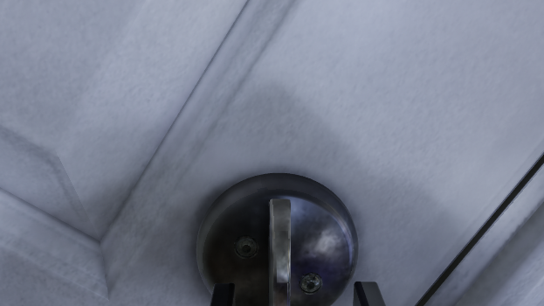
**Question:** When you look at this photo, can you tell me which of the two, the spot at [414, 30] or the spot at [115, 243], is positioned farther away from the camera that took it?
(A) the spot at [115, 243]
(B) the spot at [414, 30]
**Answer:** A

**Question:** When you look at this photo, can you tell me which of the two, the spot at [411, 132] or the spot at [284, 291], is positioned farther away from the camera that took it?
(A) the spot at [284, 291]
(B) the spot at [411, 132]
**Answer:** B

**Question:** Give the depth of the spot at [175, 12] relative to the camera.
(A) 15.9 cm
(B) 31.2 cm
(C) 61.3 cm
**Answer:** A

